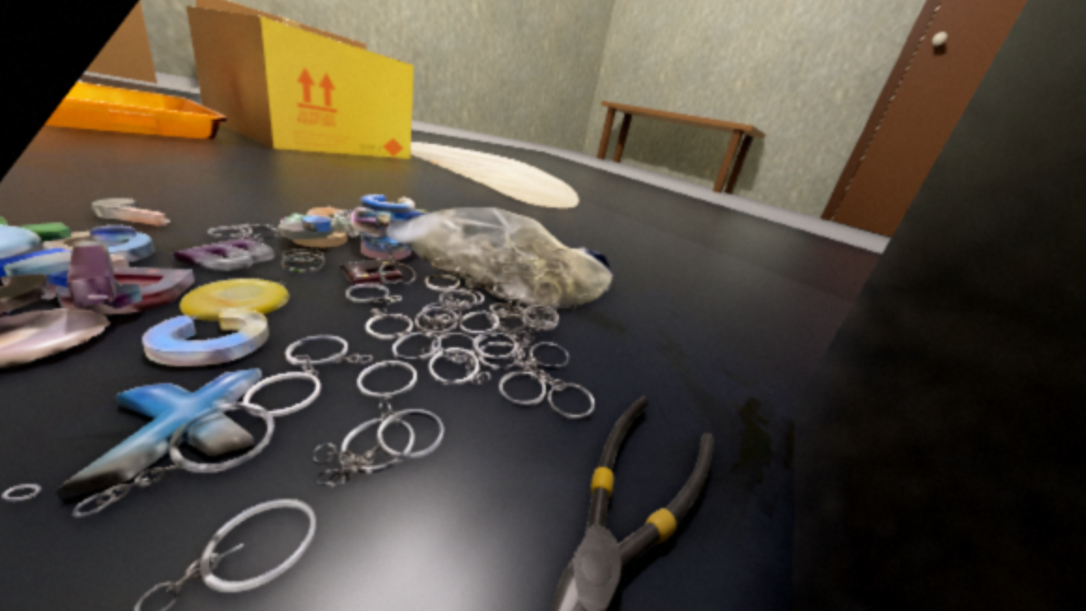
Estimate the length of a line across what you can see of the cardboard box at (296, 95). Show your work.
Physical size ≈ 20.8 cm
Edges: (289, 149), (306, 30)
Size in the image = √((306 - 289)² + (149 - 30)²) = 120 px
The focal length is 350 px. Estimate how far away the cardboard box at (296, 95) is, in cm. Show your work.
Depth = focal length × physical size / size in the image = 350 × 20.8 / 120 = 60.7 cm
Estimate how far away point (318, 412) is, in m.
0.164
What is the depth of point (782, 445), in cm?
21.4
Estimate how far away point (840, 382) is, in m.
0.150
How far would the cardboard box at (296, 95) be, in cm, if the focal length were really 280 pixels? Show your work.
Depth = focal length × physical size / size in the image = 280 × 20.8 / 120 = 48.5 cm
